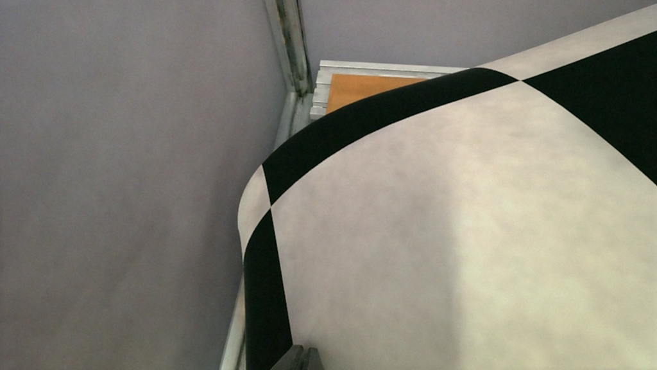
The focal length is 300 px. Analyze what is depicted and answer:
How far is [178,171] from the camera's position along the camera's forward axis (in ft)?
0.654

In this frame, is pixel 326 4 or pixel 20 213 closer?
pixel 20 213

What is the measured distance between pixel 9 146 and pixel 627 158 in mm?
210

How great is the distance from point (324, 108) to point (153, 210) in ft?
0.779

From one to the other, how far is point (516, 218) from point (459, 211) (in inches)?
0.72

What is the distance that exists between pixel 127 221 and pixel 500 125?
0.610ft

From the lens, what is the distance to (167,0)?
6.81 inches

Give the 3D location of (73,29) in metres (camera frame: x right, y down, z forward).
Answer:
(-0.102, -0.062, 0.121)

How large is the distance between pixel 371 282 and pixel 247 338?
85 millimetres

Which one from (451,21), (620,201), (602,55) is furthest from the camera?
(451,21)

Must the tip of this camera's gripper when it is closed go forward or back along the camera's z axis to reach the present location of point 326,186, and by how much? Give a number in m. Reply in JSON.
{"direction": "forward", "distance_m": 0.031}

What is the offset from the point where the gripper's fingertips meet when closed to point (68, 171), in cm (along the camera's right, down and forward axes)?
(-9.8, -6.8, 0.4)

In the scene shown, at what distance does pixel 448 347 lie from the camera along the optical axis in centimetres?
9.9

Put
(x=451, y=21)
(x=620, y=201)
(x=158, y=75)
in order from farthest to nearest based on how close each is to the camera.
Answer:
(x=451, y=21), (x=158, y=75), (x=620, y=201)

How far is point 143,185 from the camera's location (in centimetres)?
16.9

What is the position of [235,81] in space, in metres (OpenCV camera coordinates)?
(-0.083, -0.092, 0.270)

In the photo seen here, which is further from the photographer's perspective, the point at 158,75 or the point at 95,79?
the point at 158,75

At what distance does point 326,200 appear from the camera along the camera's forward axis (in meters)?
0.149

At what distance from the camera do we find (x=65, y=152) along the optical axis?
0.123m

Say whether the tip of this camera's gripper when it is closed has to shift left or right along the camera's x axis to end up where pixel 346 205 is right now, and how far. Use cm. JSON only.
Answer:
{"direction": "right", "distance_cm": 1.8}

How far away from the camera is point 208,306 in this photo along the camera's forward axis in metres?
0.262

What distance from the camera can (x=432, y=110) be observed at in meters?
0.144

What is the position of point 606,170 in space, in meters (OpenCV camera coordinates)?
(0.094, -0.005, 0.103)

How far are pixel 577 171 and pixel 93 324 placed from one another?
0.706 ft

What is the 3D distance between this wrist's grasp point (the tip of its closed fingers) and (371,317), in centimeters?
2.9

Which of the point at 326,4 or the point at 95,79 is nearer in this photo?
the point at 95,79

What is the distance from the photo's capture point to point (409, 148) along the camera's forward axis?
13.7 centimetres
